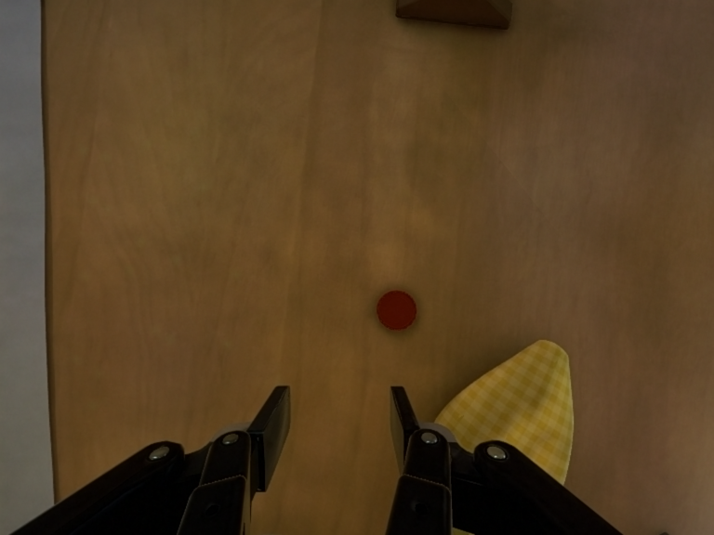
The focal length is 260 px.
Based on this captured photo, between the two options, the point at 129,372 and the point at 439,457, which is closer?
the point at 439,457

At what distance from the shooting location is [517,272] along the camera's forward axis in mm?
210

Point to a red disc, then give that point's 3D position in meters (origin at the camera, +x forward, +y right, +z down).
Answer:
(392, 306), at (0.202, 0.028, 0.030)

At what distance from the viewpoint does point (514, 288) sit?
209 millimetres

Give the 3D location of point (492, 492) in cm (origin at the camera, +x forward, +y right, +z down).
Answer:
(7.0, 3.7, 6.2)

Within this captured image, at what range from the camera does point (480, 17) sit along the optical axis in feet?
0.671

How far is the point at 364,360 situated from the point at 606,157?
26.2 centimetres

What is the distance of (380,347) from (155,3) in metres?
0.331

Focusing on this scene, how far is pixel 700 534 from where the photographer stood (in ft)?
0.688

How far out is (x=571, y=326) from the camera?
210mm

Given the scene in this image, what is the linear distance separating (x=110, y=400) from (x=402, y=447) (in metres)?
0.238

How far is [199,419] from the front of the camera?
0.201 meters

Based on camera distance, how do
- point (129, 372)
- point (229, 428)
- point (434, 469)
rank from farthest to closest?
point (129, 372), point (229, 428), point (434, 469)

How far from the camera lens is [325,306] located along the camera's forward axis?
205 millimetres

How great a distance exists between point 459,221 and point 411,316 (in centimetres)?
8.7

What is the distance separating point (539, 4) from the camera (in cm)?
21.4

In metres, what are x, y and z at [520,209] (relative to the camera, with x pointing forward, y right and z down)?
(0.211, 0.134, -0.048)
